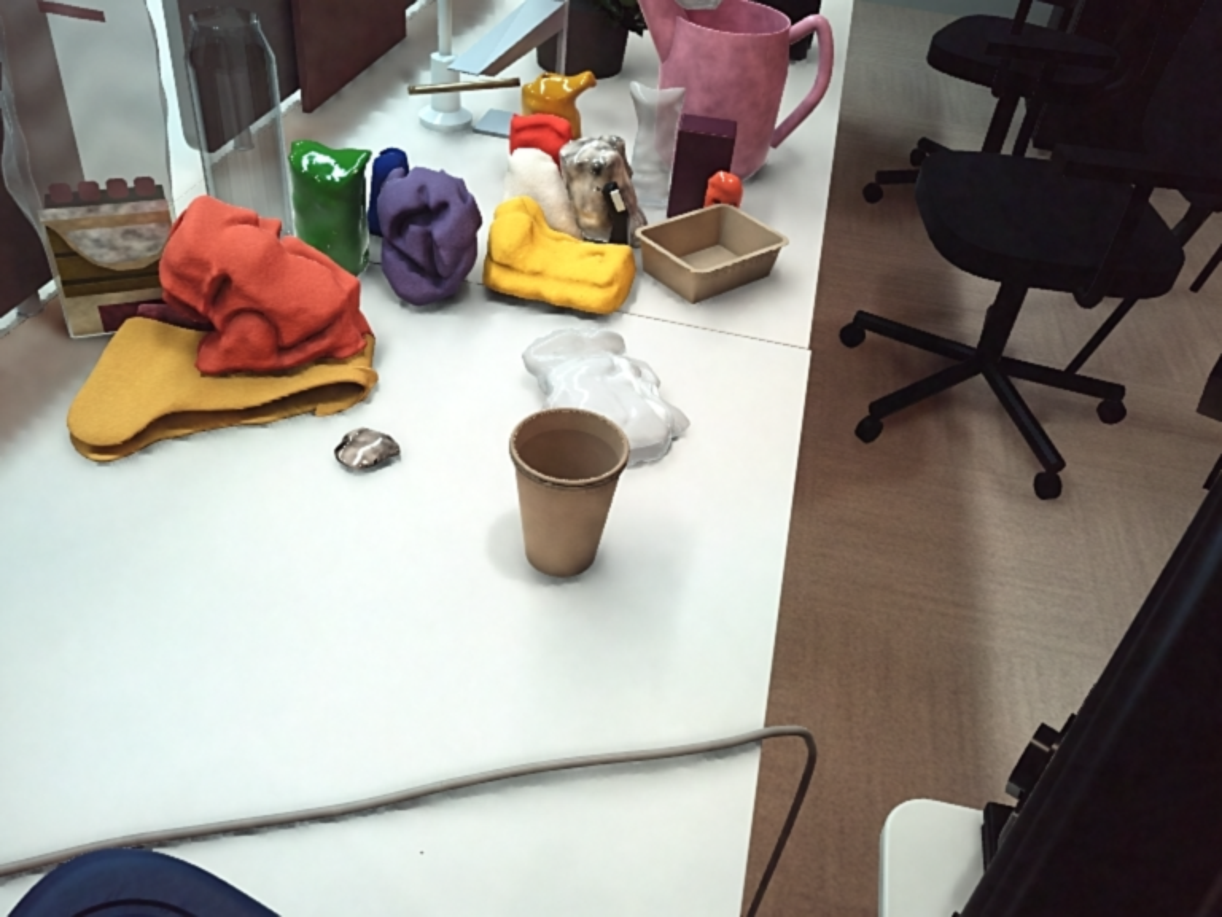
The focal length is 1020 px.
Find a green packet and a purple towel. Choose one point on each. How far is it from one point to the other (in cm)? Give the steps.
Green packet: at (331, 193), depth ≈ 96.1 cm
Purple towel: at (433, 250), depth ≈ 97.4 cm
Gap in the image plane ≈ 10.6 cm
Depth gap = 97.4 - 96.1 = 1.3 cm
Distance = √(gap in the image plane² + depth gap²) = √(10.6² + 1.3²) = 10.7 cm
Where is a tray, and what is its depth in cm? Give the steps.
Location: (705, 266)
Edges: (646, 272), (777, 231)
Span in pixels = √((777 - 646)² + (272 - 231)²) = 137 px
Physical span ≈ 14.9 cm
Distance from the camera = focal length · physical span / span in pixels = 1020 · 14.9 / 137 = 110.9 cm
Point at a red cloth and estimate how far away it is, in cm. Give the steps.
Location: (209, 249)
Edges: (162, 294), (340, 266)
Span in pixels = √((340 - 162)² + (294 - 266)²) = 180 px
Physical span ≈ 14.8 cm
Distance from the camera = focal length · physical span / span in pixels = 1020 · 14.8 / 180 = 83.9 cm
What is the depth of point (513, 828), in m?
0.587
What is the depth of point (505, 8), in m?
1.741
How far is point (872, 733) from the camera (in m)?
1.577
